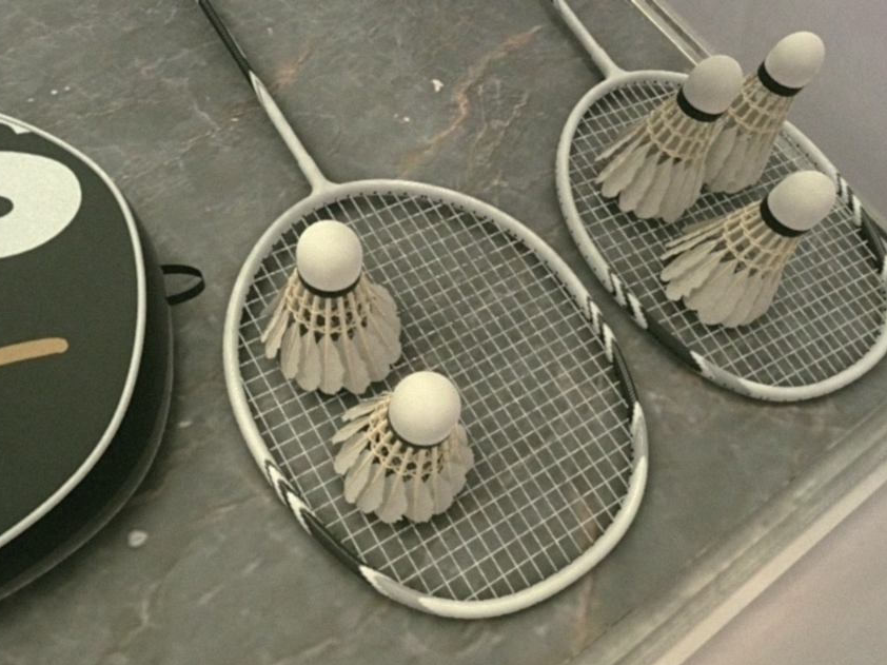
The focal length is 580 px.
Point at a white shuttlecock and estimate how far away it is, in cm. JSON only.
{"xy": [426, 425], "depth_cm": 20.3}
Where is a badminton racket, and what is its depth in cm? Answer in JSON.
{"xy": [247, 426], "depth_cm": 26.9}
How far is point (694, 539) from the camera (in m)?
0.290
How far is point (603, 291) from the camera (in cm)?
33.7
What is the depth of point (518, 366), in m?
0.312
